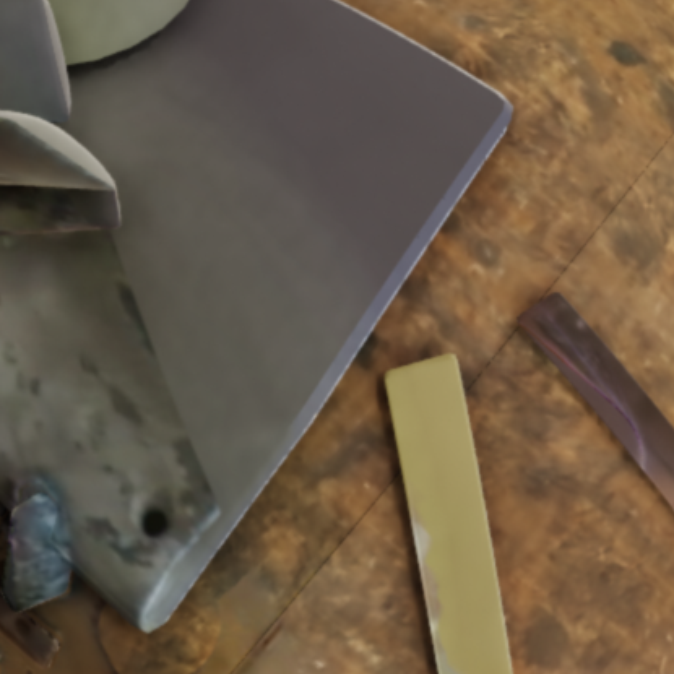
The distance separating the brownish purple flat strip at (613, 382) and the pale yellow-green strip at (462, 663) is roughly 8 cm.
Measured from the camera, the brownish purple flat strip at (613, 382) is 17 cm away.
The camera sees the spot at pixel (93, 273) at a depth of 16 cm.
